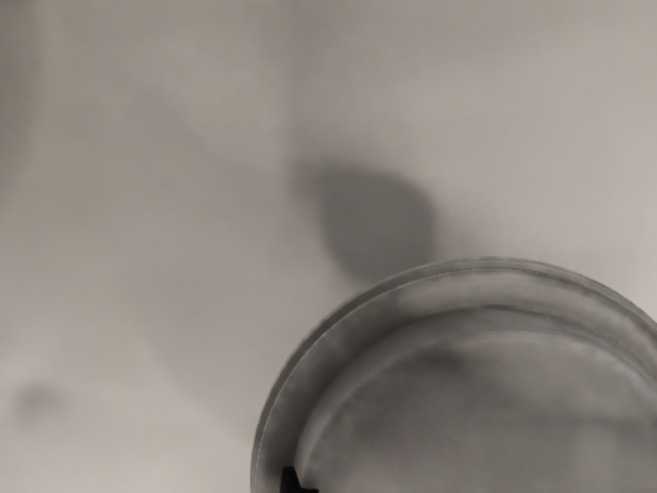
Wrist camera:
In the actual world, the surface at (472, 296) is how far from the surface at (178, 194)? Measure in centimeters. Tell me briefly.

The estimated distance from the surface at (178, 194) to the surface at (472, 296) is 12.3 centimeters.

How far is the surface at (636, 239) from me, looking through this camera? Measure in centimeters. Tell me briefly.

Seen from the camera, the surface at (636, 239) lies at a depth of 25.3 centimeters.

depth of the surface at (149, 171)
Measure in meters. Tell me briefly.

The range from the camera to the surface at (149, 171) is 0.246 meters.

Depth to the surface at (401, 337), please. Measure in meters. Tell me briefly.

The camera sees the surface at (401, 337) at a depth of 0.149 meters.

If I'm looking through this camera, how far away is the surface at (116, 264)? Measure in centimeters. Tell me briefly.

The distance between the lens and the surface at (116, 264) is 24.9 centimeters.

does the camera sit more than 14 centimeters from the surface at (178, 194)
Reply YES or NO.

YES.

